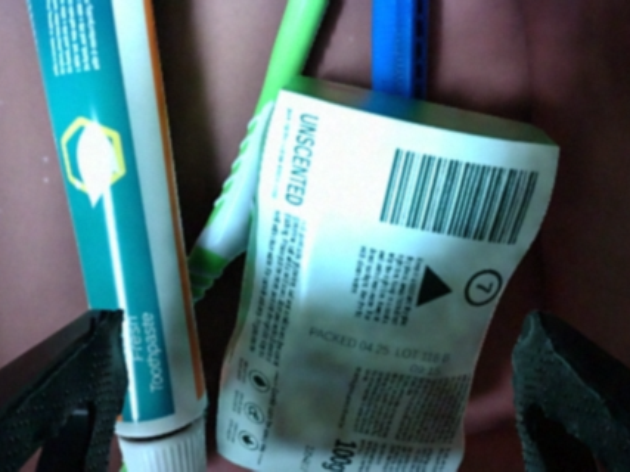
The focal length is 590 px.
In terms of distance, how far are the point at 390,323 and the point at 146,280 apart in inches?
1.93

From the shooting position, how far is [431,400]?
0.383 feet

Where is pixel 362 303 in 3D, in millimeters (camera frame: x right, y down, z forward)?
(9, 12, 107)

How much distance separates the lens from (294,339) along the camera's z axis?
11.2 cm

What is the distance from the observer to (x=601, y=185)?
0.122m

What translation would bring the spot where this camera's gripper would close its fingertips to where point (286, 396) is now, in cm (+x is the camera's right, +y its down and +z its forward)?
(-0.6, 1.6, 2.0)

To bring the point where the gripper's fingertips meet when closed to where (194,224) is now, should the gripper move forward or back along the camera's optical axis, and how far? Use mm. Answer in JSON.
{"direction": "forward", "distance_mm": 42}

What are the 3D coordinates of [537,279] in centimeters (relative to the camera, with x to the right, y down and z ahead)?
(6.0, 1.2, 15.9)

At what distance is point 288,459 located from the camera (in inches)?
5.13

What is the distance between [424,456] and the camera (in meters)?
0.126

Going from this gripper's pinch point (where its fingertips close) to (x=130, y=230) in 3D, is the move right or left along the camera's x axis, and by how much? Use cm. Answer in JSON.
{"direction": "left", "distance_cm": 3.7}

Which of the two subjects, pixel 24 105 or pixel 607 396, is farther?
pixel 24 105

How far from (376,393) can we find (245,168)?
54mm

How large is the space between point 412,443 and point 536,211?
5.5 centimetres

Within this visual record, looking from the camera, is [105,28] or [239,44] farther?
[239,44]

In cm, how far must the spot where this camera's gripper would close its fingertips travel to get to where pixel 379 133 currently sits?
3.7

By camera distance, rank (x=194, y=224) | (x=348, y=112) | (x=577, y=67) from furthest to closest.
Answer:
(x=194, y=224) > (x=577, y=67) > (x=348, y=112)

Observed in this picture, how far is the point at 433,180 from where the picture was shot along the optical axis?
102 millimetres

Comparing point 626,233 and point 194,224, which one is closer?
point 626,233

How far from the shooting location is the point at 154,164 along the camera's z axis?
0.383ft

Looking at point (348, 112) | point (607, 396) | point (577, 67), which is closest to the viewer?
point (607, 396)

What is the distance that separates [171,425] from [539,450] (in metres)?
0.072

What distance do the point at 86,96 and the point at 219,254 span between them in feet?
0.142

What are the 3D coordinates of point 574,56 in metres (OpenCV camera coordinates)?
(0.054, -0.037, 0.121)

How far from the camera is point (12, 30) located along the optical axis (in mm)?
126

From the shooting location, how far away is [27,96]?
13.0cm
